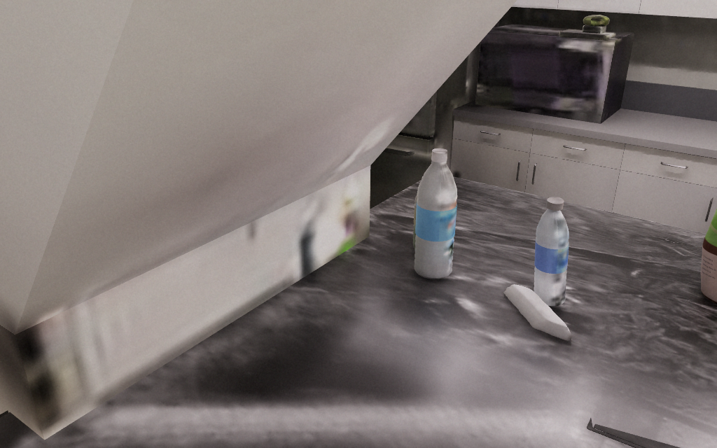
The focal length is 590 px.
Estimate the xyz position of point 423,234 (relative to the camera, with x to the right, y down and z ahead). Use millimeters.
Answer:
(131, 20, 1190)

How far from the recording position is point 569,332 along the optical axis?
3.379ft

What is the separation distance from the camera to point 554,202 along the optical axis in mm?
1074

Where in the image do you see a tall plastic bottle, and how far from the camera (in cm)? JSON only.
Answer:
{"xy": [428, 209], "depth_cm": 116.3}

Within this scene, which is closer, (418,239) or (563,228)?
(563,228)

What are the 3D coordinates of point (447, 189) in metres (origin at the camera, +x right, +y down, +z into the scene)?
(0.172, -0.067, 1.146)

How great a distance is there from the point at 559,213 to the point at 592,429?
394 millimetres

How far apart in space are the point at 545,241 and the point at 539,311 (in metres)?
0.127

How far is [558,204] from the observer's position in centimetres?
106.9

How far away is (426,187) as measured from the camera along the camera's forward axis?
3.783ft

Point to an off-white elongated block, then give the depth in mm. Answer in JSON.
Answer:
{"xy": [543, 322], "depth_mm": 1056}

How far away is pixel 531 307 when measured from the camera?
1093 mm

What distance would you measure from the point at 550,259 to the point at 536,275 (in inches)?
2.11

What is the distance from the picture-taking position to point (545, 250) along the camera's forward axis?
1098mm

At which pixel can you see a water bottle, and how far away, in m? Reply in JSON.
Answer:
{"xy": [548, 226], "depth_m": 1.083}

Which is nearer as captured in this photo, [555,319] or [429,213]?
[555,319]

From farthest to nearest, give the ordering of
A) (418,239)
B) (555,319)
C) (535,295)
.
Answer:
1. (418,239)
2. (535,295)
3. (555,319)

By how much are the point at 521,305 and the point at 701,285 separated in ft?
1.255

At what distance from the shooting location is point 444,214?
1162 millimetres

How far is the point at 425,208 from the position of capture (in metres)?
1.166
